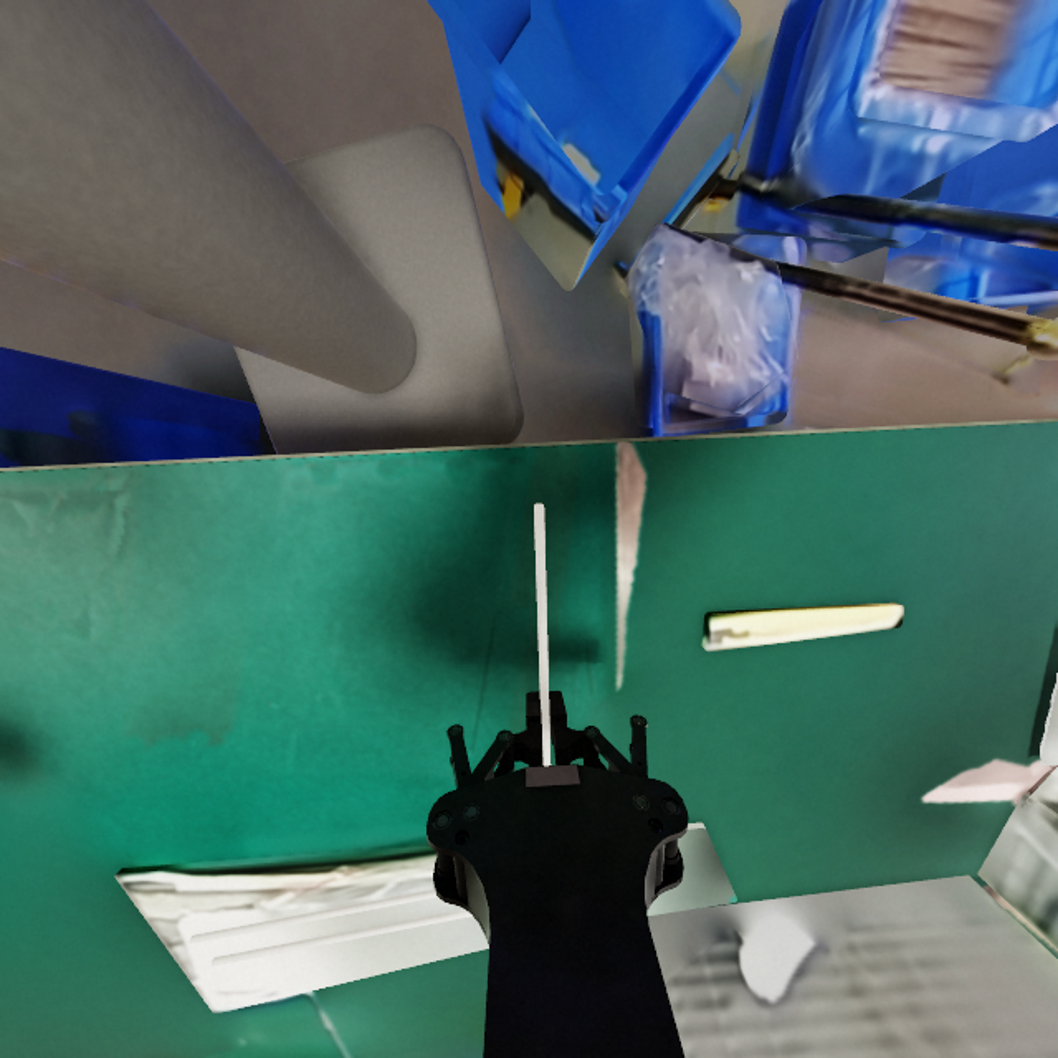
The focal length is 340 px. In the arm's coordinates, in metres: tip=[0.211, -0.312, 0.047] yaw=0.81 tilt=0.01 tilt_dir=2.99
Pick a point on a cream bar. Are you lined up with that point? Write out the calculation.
Cream bar: at (819, 620)
Where the gripper would land: (540, 660)
Offset right in the picture ≈ 0.179 m
Offset up in the picture ≈ 0.021 m
Picture right, in the arm's axes = (cos(yaw), sin(yaw)) = (cos(0.81), sin(0.81)) = (0.689, 0.724)
Picture up, in the arm's axes = (-sin(yaw), cos(yaw)) = (-0.724, 0.689)
Move = offset right × picture right + offset up × picture up = 0.179 × (0.689, 0.724) + 0.021 × (-0.724, 0.689) = (0.108, 0.144) m
Target = tip + move = (0.211, -0.312) + (0.108, 0.144) = (0.319, -0.168) m
Distance to move = √(0.108² + 0.144²) = 0.180 m
Lined up (within 0.02 m)? 0.180 ≥ 0.02, so no
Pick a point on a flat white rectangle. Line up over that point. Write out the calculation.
Flat white rectangle: at (260, 896)
Where the gripper would land: (540, 660)
Offset right in the picture ≈ -0.219 m
Offset up in the picture ≈ -0.188 m
Picture right, in the arm's axes = (cos(yaw), sin(yaw)) = (cos(0.81), sin(0.81)) = (0.689, 0.724)
Picture up, in the arm's axes = (-sin(yaw), cos(yaw)) = (-0.724, 0.689)
Move = offset right × picture right + offset up × picture up = -0.219 × (0.689, 0.724) + (-0.188) × (-0.724, 0.689) = (-0.015, -0.288) m
Target = tip + move = (0.211, -0.312) + (-0.015, -0.288) = (0.196, -0.600) m
Distance to move = √((-0.015)² + (-0.288)²) = 0.288 m
Lined up before moving (within 0.02 m)? 0.288 ≥ 0.02, so no
